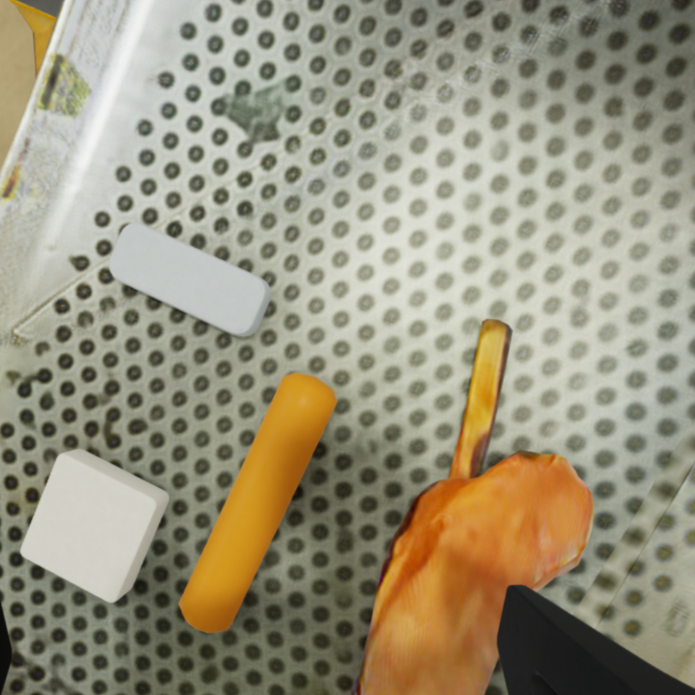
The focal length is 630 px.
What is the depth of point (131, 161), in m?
0.227
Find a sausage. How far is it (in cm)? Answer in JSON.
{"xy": [264, 468], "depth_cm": 20.9}
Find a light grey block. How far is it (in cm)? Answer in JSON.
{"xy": [196, 271], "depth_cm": 21.8}
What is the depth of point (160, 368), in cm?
23.3
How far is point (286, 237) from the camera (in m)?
0.221
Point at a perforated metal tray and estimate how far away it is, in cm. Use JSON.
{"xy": [594, 611], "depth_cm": 21.1}
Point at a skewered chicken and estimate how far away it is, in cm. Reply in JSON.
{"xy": [438, 575], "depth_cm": 20.1}
